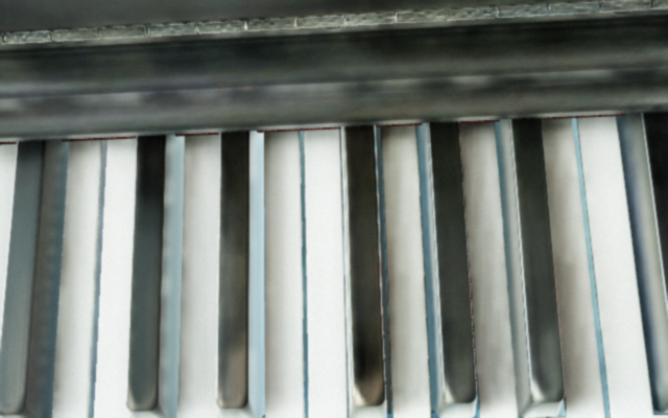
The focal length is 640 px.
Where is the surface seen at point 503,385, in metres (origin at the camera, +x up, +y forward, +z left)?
(-0.056, 0.203, -0.054)

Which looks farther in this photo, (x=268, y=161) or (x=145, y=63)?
(x=268, y=161)

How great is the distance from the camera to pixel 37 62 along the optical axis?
192mm

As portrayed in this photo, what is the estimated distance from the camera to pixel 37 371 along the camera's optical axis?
0.206 meters

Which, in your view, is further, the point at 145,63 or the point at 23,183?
the point at 23,183

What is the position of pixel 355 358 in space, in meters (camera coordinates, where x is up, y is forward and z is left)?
(-0.046, 0.196, -0.007)

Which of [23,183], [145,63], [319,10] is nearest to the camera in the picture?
[319,10]

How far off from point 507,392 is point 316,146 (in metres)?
0.102

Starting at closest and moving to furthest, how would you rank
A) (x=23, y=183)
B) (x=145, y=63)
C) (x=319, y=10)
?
(x=319, y=10) → (x=145, y=63) → (x=23, y=183)

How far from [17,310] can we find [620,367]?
193 millimetres

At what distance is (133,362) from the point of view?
0.657ft

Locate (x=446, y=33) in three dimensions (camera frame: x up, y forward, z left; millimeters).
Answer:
(51, 185, -33)

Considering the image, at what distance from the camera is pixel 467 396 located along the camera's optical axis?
19.1cm

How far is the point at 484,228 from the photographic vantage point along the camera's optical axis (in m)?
0.213

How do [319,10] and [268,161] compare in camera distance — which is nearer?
[319,10]

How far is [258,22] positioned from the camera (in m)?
0.163

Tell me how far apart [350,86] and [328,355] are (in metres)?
0.086

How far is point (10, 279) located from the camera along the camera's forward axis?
0.207m

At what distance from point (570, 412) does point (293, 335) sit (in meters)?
0.090

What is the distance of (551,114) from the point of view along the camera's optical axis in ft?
0.666

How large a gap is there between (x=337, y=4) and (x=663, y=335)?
139 millimetres

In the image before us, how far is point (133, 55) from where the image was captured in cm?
19.0

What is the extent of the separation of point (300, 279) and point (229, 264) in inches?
0.98
